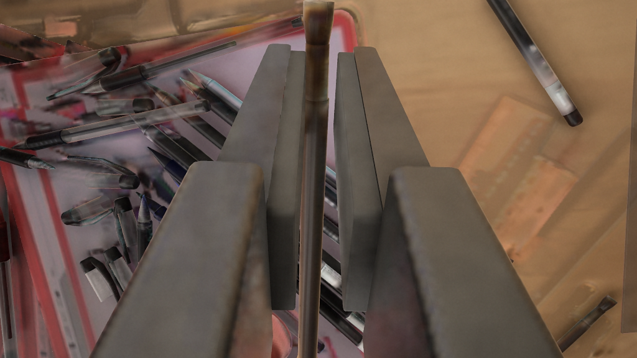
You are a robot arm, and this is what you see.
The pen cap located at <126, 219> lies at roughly 242 millimetres from the camera.
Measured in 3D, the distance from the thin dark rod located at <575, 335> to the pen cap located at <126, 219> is 260 millimetres.
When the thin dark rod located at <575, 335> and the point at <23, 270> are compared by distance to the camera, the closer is the thin dark rod located at <575, 335>.
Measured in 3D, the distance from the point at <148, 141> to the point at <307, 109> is 183 millimetres.
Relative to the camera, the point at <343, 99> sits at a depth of 65 millimetres.
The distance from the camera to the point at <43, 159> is 253 millimetres.
